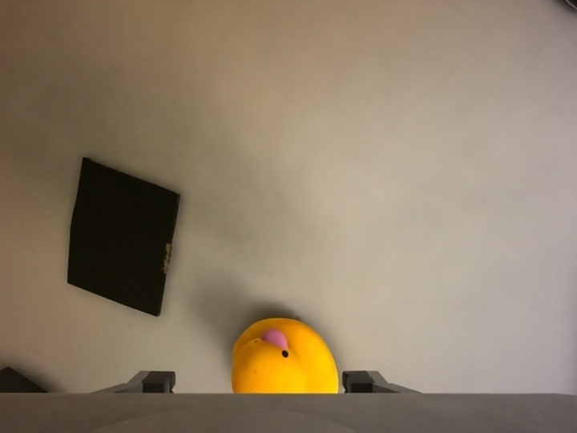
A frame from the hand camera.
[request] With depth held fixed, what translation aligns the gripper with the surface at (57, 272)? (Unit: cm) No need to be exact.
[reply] left by 18 cm, up by 4 cm
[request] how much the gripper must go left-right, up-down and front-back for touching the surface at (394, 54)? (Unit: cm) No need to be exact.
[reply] right by 8 cm, up by 18 cm, forward by 4 cm
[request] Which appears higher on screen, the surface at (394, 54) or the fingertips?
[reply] the surface at (394, 54)
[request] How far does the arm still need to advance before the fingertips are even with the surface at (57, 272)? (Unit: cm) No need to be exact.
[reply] ~16 cm
